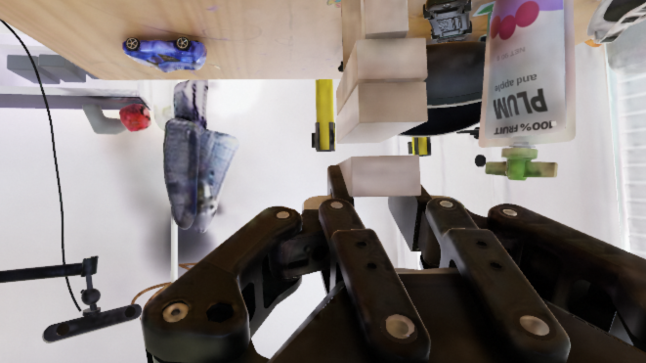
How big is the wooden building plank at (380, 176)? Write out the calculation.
Real size ≈ 3.0 cm
Endpoints: (343, 177), (420, 175)
Apparent size = √((420 − 343)² + (177 − 175)²) = 77 px
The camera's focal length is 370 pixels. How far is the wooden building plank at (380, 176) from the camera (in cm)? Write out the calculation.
Distance from the camera = focal length × real size / apparent size = 370 × 3.0 / 77 = 14.4 cm
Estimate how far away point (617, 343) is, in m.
0.07
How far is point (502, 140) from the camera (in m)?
0.26
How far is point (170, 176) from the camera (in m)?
2.02
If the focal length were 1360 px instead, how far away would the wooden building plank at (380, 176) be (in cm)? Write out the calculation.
Distance from the camera = focal length × real size / apparent size = 1360 × 3.0 / 77 = 53.0 cm
